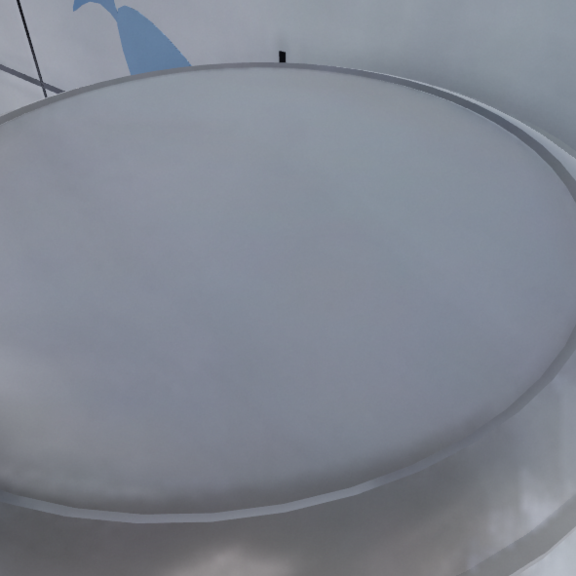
I'd like the distance from the camera to the spot at pixel (77, 573). (Unit: mm)
18

I'd like the distance from the camera to the spot at pixel (506, 310). (Unit: mm)
26

I'd like the distance from the camera to the spot at pixel (415, 416). (Unit: mm)
21

I'd like the distance from the camera to the spot at pixel (247, 537). (Unit: mm)
18

I'd like the distance from the camera to the spot at pixel (525, 81). (Unit: mm)
72

I'd like the distance from the camera to the spot at pixel (289, 100). (Unit: mm)
45

distance from camera to the spot at pixel (68, 123) (mm)?
43

what is distance between the spot at pixel (68, 123) and the spot at pixel (247, 537)
(Unit: mm)
37

